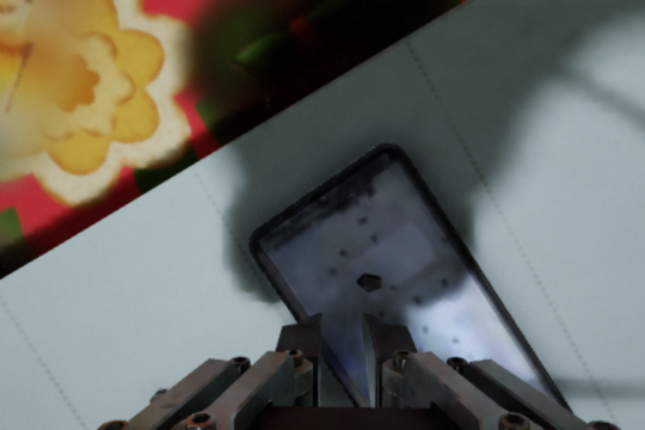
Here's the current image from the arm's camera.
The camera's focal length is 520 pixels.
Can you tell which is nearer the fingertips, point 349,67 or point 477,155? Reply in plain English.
Of the two candidates, point 349,67 and point 477,155, the one nearest the TCP is point 477,155.
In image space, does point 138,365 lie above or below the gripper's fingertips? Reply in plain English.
In the shot, point 138,365 is below the gripper's fingertips.
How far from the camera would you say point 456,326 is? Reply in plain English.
The distance between the camera and point 456,326 comes out to 0.211 meters.
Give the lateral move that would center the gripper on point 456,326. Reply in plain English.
In the left-right direction, point 456,326 is displaced from the claw by 0.047 meters to the right.
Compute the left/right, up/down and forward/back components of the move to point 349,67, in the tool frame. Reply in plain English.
Using the gripper's own axes, the move from the fingertips to point 349,67 is 0.009 meters to the right, 0.125 meters up and 0.193 meters forward.
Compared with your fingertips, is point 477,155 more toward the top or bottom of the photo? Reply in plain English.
Point 477,155 is nearer the top of the photo than the fingertips.
